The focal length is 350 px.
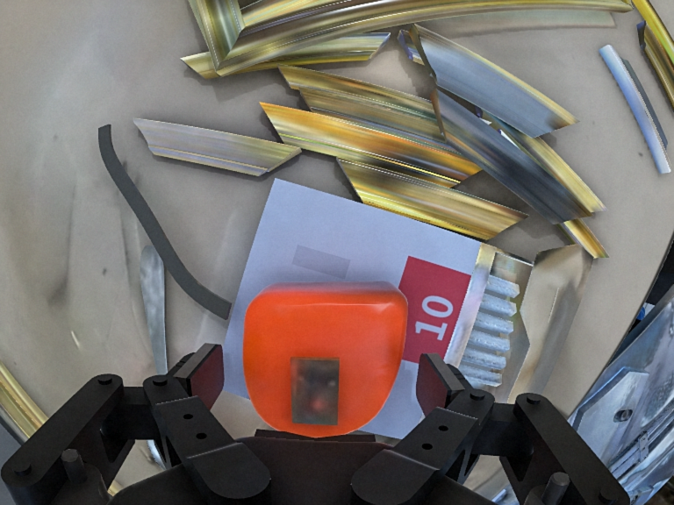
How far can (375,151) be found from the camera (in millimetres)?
186

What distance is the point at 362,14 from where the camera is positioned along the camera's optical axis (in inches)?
6.40

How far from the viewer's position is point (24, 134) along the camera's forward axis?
7.38 inches

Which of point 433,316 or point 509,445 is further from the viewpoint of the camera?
point 433,316

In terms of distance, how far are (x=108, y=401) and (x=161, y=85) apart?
0.194 m

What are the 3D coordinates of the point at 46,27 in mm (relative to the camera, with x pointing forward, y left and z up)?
(177, 252, 196)

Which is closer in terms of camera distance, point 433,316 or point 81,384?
point 433,316

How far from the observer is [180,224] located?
197 mm

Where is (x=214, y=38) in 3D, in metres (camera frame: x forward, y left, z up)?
(0.158, 0.068, 0.119)

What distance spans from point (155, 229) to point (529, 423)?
18.3cm

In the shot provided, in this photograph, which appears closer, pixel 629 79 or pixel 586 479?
pixel 586 479

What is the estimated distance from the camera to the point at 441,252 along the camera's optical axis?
0.171m

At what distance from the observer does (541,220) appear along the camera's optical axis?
0.200 m

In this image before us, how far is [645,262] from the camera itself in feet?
0.670

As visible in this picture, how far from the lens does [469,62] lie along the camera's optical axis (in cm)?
16.4

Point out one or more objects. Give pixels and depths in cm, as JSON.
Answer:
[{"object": "silver-blue molding offcut", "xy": [648, 126], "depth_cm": 18.3}, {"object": "steel spoon", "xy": [156, 311], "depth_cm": 19.8}, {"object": "orange tape measure", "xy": [303, 378], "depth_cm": 13.3}]

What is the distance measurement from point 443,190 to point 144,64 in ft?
0.697

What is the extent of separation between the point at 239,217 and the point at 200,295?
55mm
